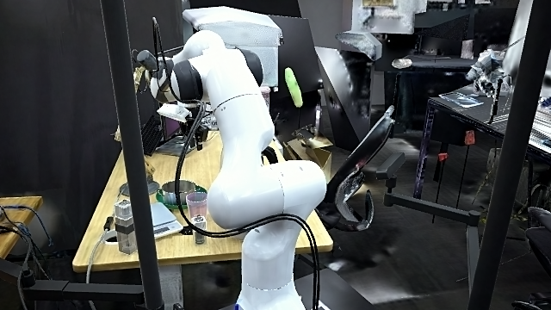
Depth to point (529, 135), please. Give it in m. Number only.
0.70
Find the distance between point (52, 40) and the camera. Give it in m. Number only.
2.16
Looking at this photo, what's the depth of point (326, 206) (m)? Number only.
2.22
